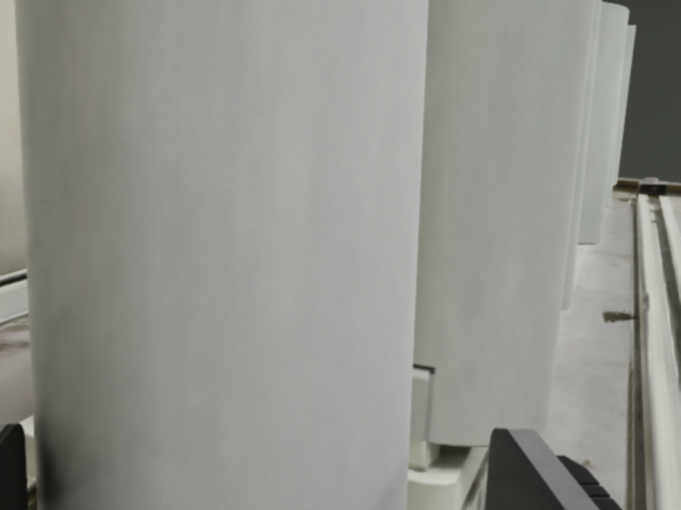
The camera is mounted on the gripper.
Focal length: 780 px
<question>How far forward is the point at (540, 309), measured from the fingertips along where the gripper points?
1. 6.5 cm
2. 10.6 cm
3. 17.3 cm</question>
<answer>2.</answer>
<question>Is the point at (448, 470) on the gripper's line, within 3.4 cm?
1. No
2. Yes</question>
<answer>1.</answer>
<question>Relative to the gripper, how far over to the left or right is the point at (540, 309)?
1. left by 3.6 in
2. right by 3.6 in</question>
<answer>2.</answer>
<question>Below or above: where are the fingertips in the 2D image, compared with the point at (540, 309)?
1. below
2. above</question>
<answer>1.</answer>
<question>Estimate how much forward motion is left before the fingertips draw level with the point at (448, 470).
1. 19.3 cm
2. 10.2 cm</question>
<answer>2.</answer>
